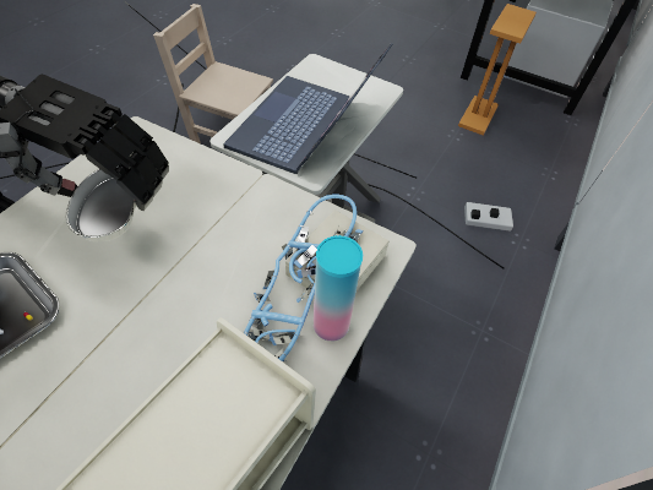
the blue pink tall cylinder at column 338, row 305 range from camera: 0.731 m
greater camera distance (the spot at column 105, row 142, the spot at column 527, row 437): The spot at column 527, row 437
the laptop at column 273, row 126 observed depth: 1.256 m
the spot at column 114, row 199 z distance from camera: 0.847 m
